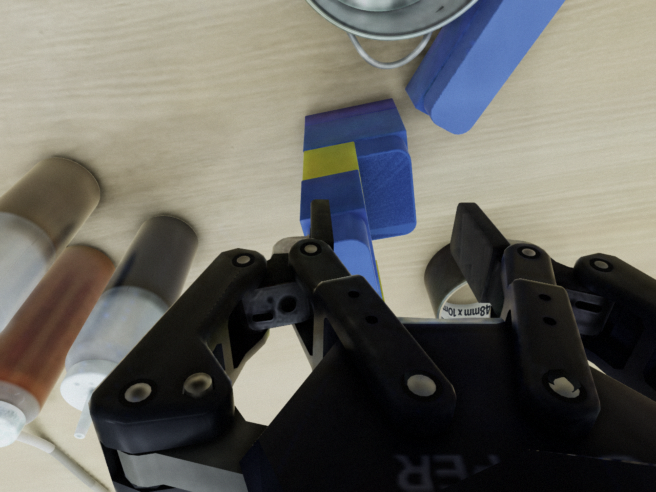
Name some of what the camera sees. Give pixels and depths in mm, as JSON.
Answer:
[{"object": "power strip cord", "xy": [27, 440], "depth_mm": 509}, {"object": "yellow toy block", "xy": [318, 161], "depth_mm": 245}]

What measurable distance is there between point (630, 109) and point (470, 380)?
32.1 cm

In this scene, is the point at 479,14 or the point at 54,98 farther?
the point at 54,98

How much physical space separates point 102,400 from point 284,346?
38.7 centimetres

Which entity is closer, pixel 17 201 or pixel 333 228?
pixel 333 228

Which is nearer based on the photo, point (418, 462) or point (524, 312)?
point (418, 462)

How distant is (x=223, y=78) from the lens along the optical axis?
28.9 centimetres

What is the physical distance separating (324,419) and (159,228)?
11.55 inches

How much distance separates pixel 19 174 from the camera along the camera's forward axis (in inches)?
12.84

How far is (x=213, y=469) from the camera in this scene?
2.87 inches

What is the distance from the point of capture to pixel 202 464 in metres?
0.07

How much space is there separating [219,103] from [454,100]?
158 millimetres

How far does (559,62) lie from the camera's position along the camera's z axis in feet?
0.95

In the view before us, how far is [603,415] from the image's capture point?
76mm

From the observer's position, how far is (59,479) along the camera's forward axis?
1.973 feet

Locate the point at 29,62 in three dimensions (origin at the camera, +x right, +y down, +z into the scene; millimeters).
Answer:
(-193, -119, 279)

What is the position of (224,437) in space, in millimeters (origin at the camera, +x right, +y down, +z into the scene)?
(-19, 34, 78)

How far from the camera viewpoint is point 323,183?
222mm
